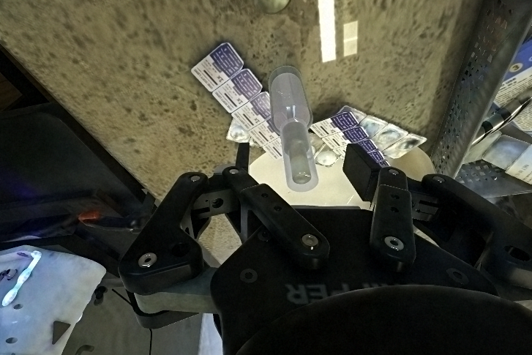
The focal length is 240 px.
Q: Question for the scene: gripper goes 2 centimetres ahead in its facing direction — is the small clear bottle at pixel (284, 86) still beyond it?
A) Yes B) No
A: A
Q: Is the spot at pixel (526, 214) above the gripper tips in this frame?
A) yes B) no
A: B
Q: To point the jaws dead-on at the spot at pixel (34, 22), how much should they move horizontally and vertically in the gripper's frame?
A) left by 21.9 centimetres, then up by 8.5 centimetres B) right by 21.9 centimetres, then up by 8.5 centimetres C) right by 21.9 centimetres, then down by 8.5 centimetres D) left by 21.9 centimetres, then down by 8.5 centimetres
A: A
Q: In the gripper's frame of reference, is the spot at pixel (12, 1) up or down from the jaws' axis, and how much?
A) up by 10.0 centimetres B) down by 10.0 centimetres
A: A
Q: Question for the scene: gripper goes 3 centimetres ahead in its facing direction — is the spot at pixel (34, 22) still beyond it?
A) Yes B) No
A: A
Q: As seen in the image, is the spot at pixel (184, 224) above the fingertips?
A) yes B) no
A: B
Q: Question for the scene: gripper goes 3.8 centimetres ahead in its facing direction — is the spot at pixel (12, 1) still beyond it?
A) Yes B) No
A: A
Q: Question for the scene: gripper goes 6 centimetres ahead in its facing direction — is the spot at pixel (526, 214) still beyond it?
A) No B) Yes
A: B
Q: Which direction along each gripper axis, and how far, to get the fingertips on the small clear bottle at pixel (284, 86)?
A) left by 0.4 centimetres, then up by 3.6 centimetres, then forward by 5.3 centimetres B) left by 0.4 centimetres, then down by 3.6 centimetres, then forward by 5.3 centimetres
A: A
